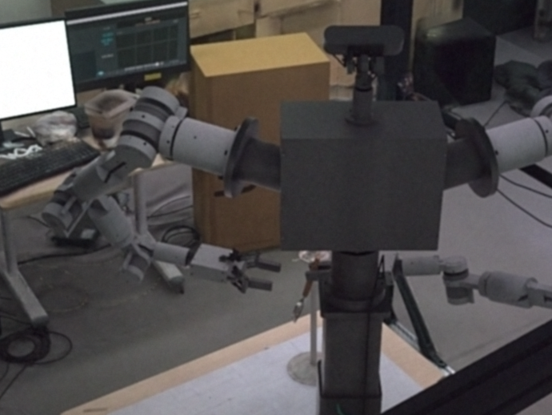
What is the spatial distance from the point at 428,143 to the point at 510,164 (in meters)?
0.211

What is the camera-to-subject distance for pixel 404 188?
2.252 m

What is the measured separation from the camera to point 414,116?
2272 mm

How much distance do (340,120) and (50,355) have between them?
2350 millimetres

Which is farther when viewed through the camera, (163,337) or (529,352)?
(163,337)

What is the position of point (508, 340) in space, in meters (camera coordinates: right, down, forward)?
(0.883, 0.503, 4.361)

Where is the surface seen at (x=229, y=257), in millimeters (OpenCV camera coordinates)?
(-115, 123, 2819)

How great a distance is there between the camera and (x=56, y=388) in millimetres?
4114

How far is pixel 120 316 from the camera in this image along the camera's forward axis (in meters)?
4.482

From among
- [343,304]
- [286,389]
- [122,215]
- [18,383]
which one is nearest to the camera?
[343,304]

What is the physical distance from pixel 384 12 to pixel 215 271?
137.4 centimetres

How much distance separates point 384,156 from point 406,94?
1734 millimetres

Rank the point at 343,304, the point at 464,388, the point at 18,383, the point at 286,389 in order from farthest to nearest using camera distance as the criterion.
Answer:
the point at 18,383 > the point at 286,389 > the point at 343,304 > the point at 464,388

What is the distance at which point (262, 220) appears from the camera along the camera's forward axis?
4804mm

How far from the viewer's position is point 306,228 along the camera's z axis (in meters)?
2.298

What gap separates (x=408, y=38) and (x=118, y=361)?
157.9 cm

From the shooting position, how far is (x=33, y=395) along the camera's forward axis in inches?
160.79

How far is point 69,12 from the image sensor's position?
4.232m

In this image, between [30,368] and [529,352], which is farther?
[30,368]

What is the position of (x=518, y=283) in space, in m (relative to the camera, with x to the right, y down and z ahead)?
(0.537, 0.167, 2.538)

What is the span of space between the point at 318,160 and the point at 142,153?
0.361 metres

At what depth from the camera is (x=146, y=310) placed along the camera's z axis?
177.71 inches

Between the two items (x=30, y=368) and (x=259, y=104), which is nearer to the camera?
(x=30, y=368)
